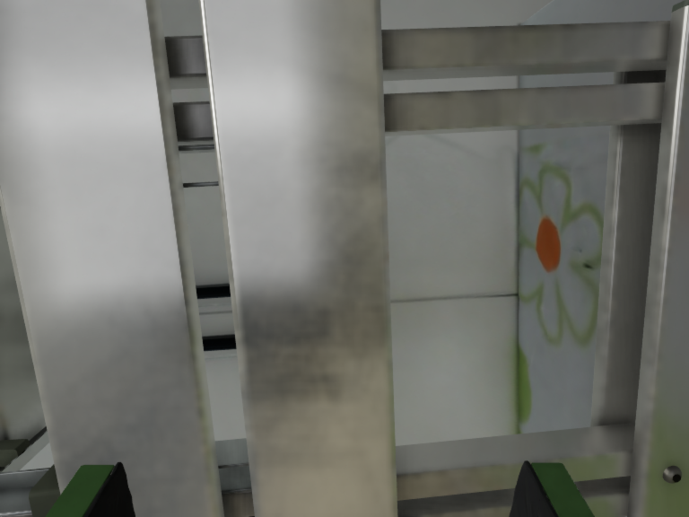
Prompt: Would you say the point at (611,235) is behind the point at (387,325), depth-wise, from the camera's view? Return a boolean.
Response: True

Prompt: From where the camera stands, is the point at (35,420) or the point at (81,404) closer?
Response: point at (81,404)

Prompt: More than 10 cm between the camera and the point at (288,372)? Return a boolean.
Response: True

Prompt: Depth reading at the point at (494,250) (cm)?
Response: 49.4

Prompt: How far is the point at (635,104) from where the picture was taken (cm)?
Response: 15.5

Prompt: Compute the norm of the vector from the point at (635,104) to the point at (611,235). [cm]
Response: 5.7

Prompt: Estimate, in the real 3D scene, the distance from the point at (288,372) to the point at (387,325). [cm]
Response: 3.9

Prompt: Judging from the image, how far is the point at (494,250) from the point at (81,404) (cm)?
Response: 44.1

